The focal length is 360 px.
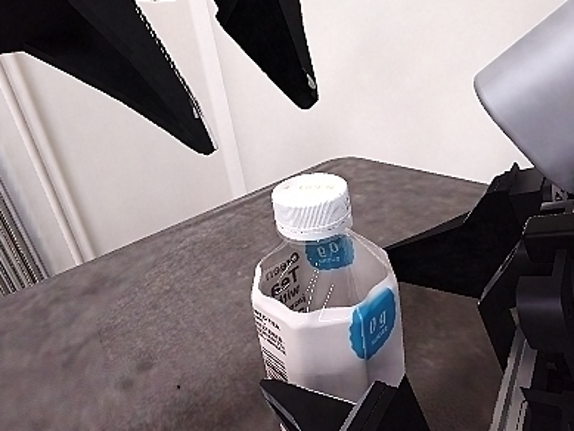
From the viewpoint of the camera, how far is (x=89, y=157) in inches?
39.75

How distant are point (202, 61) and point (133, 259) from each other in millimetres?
801

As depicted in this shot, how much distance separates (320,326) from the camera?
134mm

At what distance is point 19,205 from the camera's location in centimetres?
109.9

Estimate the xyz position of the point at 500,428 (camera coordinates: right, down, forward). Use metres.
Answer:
(0.049, 0.048, 0.088)

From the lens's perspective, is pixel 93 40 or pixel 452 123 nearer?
pixel 93 40

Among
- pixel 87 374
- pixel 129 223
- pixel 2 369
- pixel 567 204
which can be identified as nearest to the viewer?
pixel 567 204

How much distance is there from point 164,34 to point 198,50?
0.11 m

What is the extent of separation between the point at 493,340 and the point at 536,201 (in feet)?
0.20

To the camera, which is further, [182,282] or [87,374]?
[182,282]

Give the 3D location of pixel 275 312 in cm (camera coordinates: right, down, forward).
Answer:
(-0.5, 3.6, 14.1)

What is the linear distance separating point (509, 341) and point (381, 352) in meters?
0.05

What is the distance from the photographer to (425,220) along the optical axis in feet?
1.65

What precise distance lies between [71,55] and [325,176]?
108 mm

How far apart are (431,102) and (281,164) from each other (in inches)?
21.45

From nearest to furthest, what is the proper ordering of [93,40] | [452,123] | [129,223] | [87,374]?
[93,40], [87,374], [452,123], [129,223]

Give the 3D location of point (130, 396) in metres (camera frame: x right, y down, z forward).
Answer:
(-0.138, 0.157, 0.329)

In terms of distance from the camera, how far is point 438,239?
0.17 m

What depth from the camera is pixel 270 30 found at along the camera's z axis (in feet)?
0.52

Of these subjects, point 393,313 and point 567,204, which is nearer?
point 567,204

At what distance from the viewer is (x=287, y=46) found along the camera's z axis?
0.15 meters

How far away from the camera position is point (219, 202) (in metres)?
1.30

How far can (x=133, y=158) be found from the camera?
3.545 feet
